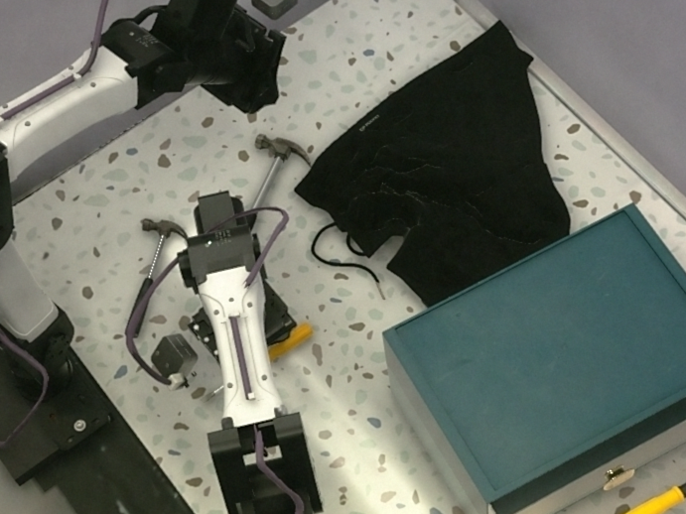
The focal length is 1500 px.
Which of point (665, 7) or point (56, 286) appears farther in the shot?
point (56, 286)

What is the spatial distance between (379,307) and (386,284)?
33 millimetres

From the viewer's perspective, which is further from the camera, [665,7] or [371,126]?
[371,126]

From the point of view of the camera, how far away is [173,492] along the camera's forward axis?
1764 mm

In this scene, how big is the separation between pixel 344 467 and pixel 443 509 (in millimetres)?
126

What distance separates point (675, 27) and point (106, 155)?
76.8 cm

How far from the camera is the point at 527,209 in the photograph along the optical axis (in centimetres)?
184.1

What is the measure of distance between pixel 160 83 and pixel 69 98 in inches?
4.33

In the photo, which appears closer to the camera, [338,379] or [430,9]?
[338,379]

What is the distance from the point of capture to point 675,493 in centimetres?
159.9

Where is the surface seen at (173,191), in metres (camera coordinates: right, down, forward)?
(-0.223, -0.087, 1.970)

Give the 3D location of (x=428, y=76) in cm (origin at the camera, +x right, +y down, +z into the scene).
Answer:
(11.3, -23.9, 199.5)

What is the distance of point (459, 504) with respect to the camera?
5.667ft

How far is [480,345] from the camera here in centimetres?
164.5

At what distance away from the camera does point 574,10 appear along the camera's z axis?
1875 mm

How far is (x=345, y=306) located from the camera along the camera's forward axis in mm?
1865

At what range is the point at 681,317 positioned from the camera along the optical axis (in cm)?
164.0
